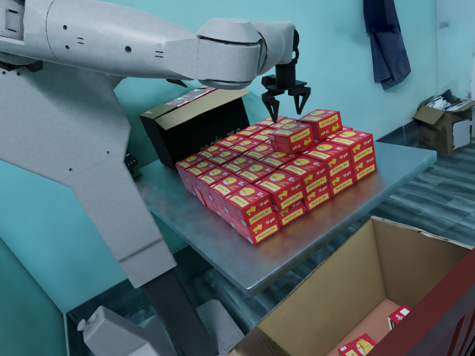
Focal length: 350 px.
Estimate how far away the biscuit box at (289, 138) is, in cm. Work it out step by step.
Real size ≈ 14.6 cm
Endpoints: (272, 148), (311, 127)
Size in pixels = √((311 − 272)² + (148 − 127)²) = 44 px
Depth = focal length × real size ÷ size in pixels = 350 × 14.6 ÷ 44 = 116.1 cm
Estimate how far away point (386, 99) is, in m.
2.488
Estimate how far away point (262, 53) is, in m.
0.684
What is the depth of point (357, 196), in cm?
101.0
